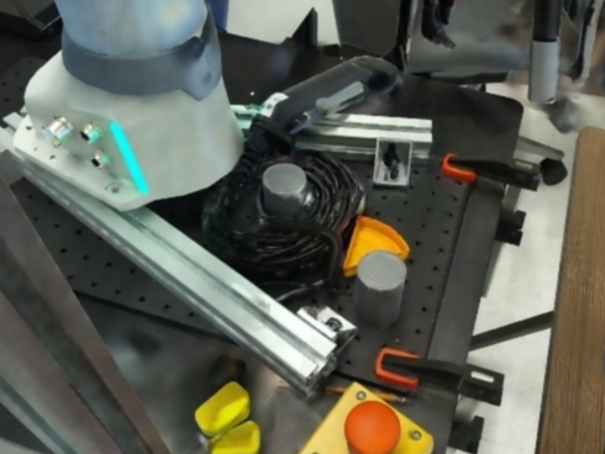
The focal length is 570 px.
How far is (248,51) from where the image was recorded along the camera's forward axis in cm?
83.0

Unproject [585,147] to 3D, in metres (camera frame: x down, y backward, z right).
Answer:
(-0.101, -0.694, 0.357)

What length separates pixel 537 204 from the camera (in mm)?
1576

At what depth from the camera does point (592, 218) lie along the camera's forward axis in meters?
0.618

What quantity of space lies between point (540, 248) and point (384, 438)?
4.113 ft

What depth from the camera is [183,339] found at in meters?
0.535

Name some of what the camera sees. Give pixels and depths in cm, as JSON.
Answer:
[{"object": "yellow toy", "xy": [240, 445], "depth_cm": 45.4}, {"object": "gray cylinder", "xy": [384, 267], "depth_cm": 48.7}, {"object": "yellow box", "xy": [362, 441], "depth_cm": 36.5}]

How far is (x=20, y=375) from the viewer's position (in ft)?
0.598

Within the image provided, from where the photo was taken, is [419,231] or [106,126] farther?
[419,231]

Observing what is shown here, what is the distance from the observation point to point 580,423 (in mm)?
470

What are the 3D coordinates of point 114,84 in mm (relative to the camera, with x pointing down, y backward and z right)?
(-112, -473, -147)

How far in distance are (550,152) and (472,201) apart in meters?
1.057

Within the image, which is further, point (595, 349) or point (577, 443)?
point (595, 349)

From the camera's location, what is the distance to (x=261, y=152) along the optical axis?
1.861ft

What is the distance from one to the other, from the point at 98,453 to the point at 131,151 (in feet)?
1.049

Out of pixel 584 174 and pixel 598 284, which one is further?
pixel 584 174

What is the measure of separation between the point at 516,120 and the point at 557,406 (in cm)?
38.5

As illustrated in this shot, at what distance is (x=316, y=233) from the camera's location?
54.1 cm
